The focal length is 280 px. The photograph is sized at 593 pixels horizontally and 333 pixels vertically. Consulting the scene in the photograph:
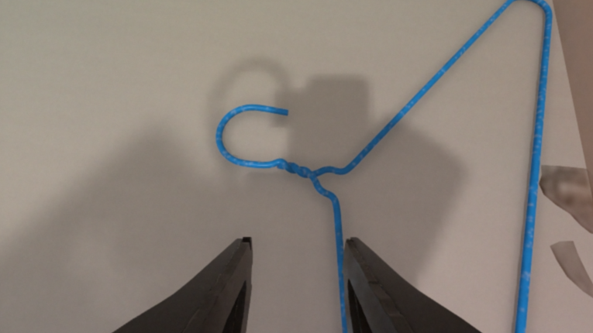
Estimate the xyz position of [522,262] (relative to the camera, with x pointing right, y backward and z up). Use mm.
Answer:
(124, -151, -53)

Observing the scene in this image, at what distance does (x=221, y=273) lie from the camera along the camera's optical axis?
0.068 metres

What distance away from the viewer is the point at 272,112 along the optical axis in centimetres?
18.7

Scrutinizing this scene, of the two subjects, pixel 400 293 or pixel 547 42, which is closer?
pixel 400 293

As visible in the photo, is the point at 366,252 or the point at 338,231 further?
the point at 338,231

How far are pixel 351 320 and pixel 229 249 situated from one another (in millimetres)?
42

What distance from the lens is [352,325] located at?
80mm

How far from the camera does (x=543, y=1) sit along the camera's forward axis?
0.717 feet

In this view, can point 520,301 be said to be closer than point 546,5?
Yes

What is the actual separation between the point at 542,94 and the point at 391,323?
22.0cm

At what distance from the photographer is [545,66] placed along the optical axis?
0.196m

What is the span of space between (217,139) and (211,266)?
11.8 centimetres

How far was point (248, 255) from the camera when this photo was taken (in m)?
0.089

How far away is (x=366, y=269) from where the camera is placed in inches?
2.72

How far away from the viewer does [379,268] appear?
2.76 inches

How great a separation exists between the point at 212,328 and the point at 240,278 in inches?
0.97

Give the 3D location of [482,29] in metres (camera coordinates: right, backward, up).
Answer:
(0.141, -0.209, 0.104)

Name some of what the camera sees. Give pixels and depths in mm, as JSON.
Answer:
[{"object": "blue hanger", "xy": [532, 209], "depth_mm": 160}]
